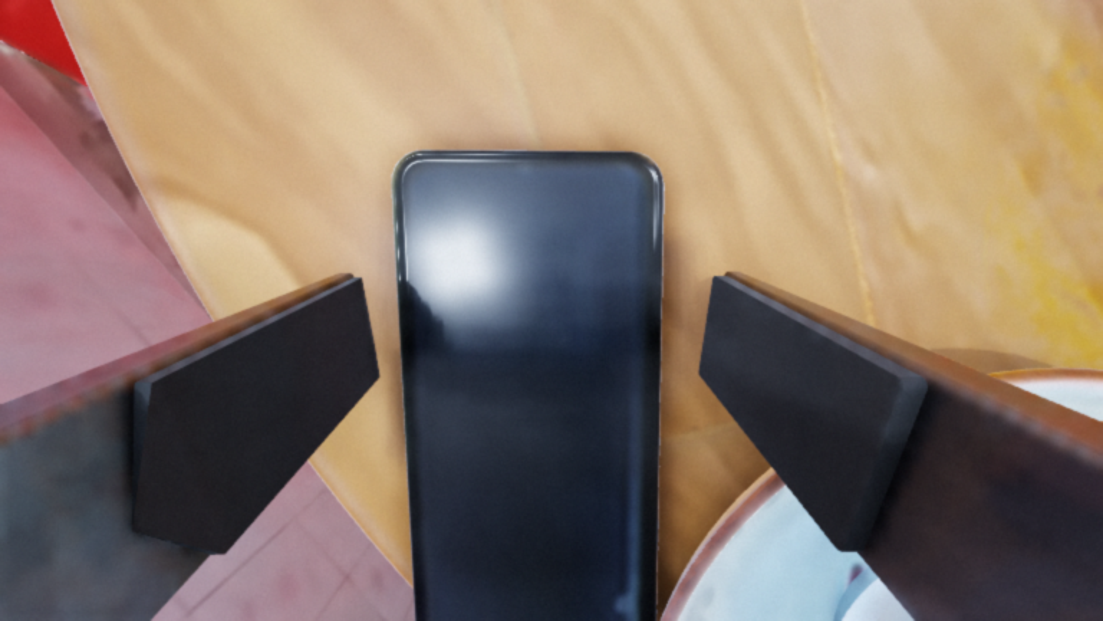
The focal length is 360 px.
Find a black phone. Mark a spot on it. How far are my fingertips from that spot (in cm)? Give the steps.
Where the fingertips would meet: pixel (540, 328), depth ≈ 9.5 cm
Black phone: pixel (496, 454), depth ≈ 11.3 cm
Ahead = object depth − fingertip depth = 11.3 − 9.5 = 1.8 cm
Right of the fingertips ≈ -1.4 cm
Down from the fingertips ≈ 4.1 cm
Distance = √(ahead² + right² + down²) = √(1.8² + (-1.4)² + 4.1²) = 4.7 cm
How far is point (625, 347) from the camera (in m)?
0.110
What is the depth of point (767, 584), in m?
0.122
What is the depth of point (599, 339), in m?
0.110
